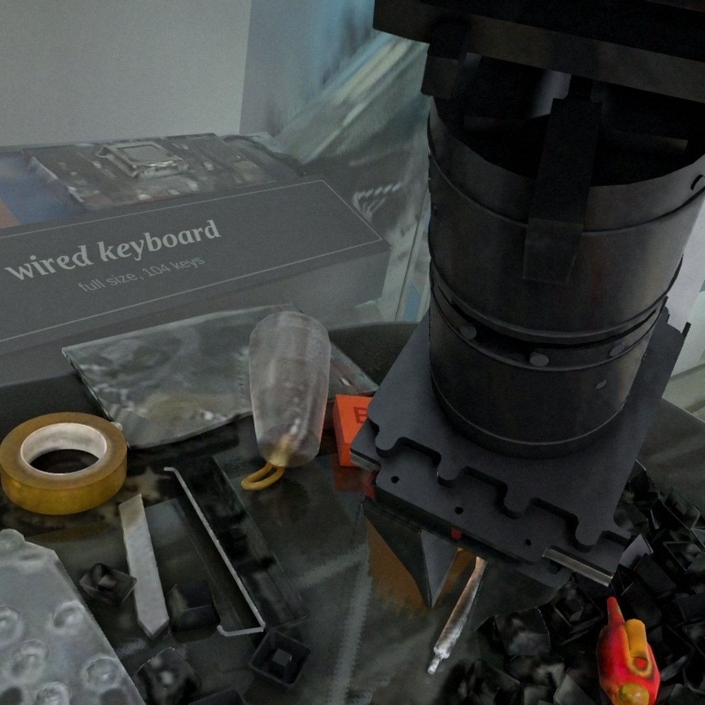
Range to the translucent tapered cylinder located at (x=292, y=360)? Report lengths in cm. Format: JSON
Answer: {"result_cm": 37.7}
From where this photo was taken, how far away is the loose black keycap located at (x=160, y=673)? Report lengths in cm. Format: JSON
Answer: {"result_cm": 26.2}
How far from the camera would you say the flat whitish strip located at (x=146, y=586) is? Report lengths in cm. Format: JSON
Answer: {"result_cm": 29.6}
